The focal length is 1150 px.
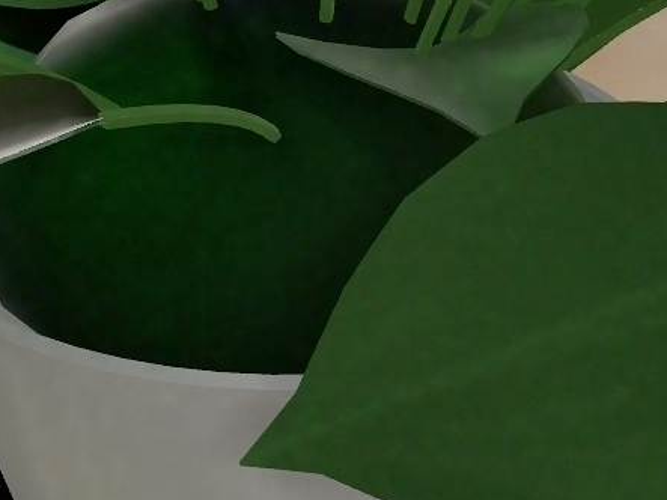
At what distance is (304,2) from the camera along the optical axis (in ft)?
0.474

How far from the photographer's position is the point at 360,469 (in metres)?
0.104

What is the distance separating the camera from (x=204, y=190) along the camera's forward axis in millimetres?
128

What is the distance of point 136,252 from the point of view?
12.9 centimetres

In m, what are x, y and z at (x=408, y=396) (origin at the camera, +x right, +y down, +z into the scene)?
(0.007, 0.013, 0.103)

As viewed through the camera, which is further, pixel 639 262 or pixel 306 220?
pixel 306 220

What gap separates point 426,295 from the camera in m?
0.103

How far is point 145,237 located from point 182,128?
0.043ft

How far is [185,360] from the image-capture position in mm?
129

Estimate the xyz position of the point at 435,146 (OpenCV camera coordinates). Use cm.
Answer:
(1.2, -1.2, 13.2)

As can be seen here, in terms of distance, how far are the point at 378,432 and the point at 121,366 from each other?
31 millimetres

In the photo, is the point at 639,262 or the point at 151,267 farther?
the point at 151,267

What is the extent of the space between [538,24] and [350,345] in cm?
5.3

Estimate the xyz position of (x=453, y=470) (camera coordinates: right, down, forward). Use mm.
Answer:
(10, 19, 99)

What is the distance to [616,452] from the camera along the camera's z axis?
93 millimetres

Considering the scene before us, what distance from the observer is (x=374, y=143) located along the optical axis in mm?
130

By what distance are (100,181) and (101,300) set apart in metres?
0.014

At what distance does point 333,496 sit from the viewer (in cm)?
13.3

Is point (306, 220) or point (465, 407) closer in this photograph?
point (465, 407)

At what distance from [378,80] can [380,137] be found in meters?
0.012
